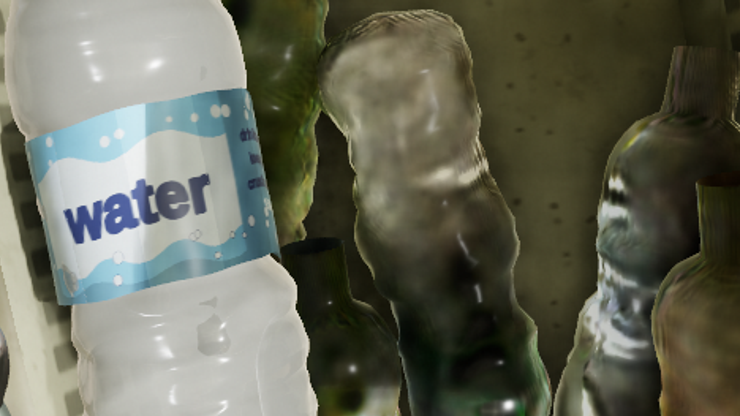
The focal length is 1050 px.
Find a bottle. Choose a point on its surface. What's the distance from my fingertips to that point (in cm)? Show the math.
Where the fingertips would meet: pixel (404, 270), depth ≈ 13.7 cm
Bottle: pixel (464, 320), depth ≈ 42.3 cm
Forward = object depth − fingertip depth = 42.3 − 13.7 = 28.6 cm
Right of the fingertips ≈ 5.9 cm
Down from the fingertips ≈ 1.6 cm
Total distance = √(forward² + right² + down²) = √(28.6² + 5.9² + 1.6²) = 29.2 cm
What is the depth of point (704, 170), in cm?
39.3
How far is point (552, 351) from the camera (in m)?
0.475
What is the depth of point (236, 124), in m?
0.374
